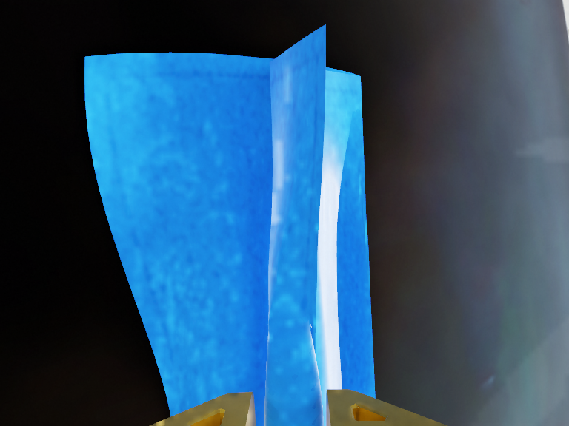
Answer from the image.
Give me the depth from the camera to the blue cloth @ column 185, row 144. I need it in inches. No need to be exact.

5 inches or so.

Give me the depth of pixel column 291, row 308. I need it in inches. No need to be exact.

4 inches or so.

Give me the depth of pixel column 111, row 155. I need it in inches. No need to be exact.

4 inches or so.

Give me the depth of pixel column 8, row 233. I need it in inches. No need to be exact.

4 inches or so.

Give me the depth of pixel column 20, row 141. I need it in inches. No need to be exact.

4 inches or so.

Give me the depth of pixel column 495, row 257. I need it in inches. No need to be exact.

9 inches or so.

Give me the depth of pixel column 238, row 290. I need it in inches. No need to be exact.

Maybe 5 inches.

